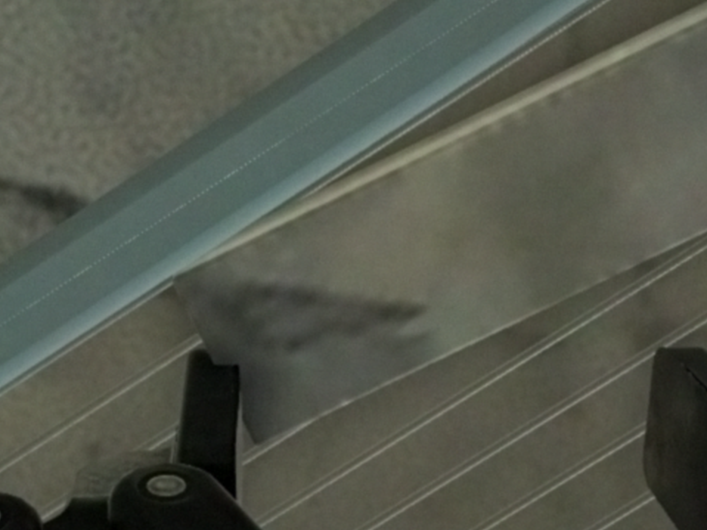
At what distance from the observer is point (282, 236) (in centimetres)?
15.0

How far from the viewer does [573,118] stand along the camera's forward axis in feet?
0.501

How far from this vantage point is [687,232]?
0.517 ft

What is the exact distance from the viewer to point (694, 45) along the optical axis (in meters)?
0.153

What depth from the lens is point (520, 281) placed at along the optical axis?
15.5cm

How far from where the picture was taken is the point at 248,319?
5.95 inches

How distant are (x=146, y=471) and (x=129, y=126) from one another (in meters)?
0.065

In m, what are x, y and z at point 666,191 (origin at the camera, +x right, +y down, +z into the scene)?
(0.041, -0.010, 0.156)

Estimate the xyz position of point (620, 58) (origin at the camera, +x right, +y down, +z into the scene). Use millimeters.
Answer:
(35, -28, 154)

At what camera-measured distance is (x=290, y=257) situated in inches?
5.93

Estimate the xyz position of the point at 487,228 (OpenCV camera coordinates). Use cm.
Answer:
(1.8, -0.5, 15.4)

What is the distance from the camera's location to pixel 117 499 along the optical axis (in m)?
0.114

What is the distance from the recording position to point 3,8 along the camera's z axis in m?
0.161
